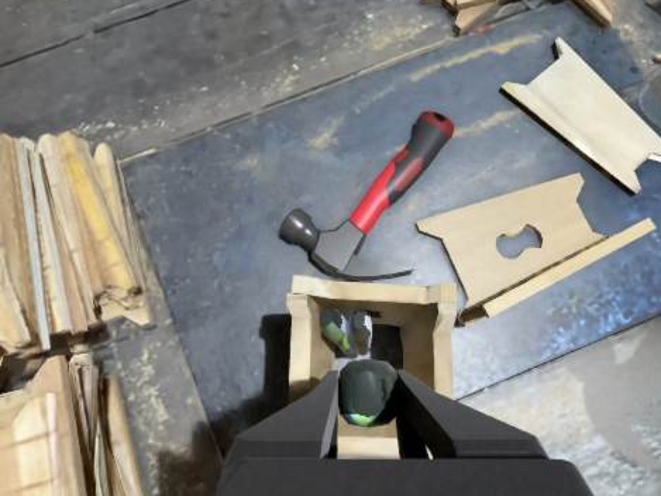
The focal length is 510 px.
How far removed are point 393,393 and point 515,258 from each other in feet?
1.085

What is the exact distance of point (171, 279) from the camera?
463 mm

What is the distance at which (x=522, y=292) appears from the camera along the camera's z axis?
36.9 centimetres

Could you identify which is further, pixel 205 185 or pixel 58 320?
pixel 205 185

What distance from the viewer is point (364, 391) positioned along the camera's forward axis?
16.0 cm

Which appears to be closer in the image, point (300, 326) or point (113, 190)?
point (300, 326)

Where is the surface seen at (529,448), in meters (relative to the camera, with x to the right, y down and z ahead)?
(0.040, 0.040, 0.101)

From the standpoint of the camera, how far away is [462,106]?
0.497m

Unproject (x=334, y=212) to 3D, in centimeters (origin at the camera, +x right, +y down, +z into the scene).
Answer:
(0.4, -3.3, 47.5)

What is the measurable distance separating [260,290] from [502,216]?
0.229 m

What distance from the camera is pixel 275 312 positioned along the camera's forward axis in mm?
454

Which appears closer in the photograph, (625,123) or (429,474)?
(429,474)

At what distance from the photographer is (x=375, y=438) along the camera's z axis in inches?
11.53

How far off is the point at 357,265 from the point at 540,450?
1.103 feet

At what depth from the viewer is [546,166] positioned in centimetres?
48.0

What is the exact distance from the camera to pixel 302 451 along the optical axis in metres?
0.101

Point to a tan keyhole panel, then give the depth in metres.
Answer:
(572, 252), 0.451 metres

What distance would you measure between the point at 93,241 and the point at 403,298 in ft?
0.923
